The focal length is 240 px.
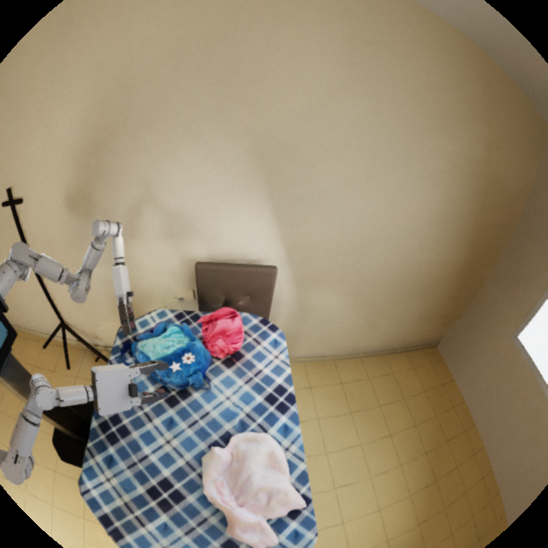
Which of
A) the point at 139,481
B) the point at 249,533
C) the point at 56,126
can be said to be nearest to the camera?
the point at 249,533

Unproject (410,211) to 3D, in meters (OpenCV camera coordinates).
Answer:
(0.798, -0.368, 1.200)

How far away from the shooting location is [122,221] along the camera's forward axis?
1063 mm

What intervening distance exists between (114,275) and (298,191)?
90.2 cm

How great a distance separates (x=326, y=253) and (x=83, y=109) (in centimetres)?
151.5

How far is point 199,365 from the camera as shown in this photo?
88.0 centimetres

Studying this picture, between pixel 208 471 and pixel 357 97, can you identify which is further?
pixel 357 97

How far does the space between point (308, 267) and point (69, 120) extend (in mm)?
1560

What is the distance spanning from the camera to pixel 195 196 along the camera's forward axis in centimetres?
104.9

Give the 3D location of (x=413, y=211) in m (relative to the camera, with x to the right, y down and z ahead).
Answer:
(0.818, -0.370, 1.201)

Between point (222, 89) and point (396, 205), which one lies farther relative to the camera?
point (396, 205)

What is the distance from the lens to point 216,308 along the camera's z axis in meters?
1.354

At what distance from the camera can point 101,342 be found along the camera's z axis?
1669mm

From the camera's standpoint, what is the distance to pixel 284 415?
31.97 inches

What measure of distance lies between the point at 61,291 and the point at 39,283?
20.2 centimetres

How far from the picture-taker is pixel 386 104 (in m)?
0.831

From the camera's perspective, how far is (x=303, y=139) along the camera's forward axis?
36.75 inches
